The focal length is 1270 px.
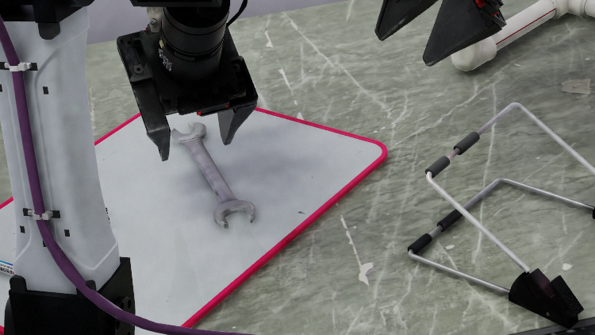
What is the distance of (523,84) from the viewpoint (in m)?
1.402

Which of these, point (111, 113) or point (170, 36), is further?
point (111, 113)

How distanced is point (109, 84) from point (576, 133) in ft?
1.814

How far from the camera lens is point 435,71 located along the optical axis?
4.757 ft

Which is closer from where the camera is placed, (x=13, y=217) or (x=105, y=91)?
(x=13, y=217)

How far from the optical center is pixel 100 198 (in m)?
0.886

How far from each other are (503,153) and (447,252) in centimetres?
17.7

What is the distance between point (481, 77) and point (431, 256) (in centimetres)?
34.1

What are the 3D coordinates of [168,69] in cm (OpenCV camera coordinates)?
(-11.8, -9.0, 116.1)

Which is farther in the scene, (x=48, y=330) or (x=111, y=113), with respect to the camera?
(x=111, y=113)

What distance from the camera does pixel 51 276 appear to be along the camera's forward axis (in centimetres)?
87.0

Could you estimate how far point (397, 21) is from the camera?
115.7 centimetres

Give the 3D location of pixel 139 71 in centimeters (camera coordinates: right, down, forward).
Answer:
(-14.9, -9.0, 119.3)

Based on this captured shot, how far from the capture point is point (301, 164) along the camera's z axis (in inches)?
51.05

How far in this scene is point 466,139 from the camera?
1.119 m

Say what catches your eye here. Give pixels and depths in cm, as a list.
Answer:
- silver wrench [204,164]: 130.6 cm
- stand [556,309]: 104.3 cm

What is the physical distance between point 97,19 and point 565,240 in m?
0.710

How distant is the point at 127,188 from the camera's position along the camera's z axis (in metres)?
1.293
